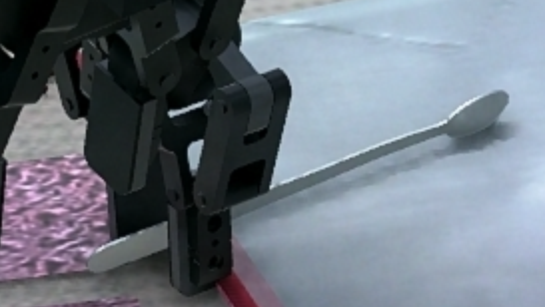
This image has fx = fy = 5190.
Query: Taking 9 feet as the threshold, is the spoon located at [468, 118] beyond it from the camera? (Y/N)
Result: N
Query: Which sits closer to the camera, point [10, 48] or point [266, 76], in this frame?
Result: point [10, 48]
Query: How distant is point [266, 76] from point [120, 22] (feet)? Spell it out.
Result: one foot
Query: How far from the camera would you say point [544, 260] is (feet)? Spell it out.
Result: six feet
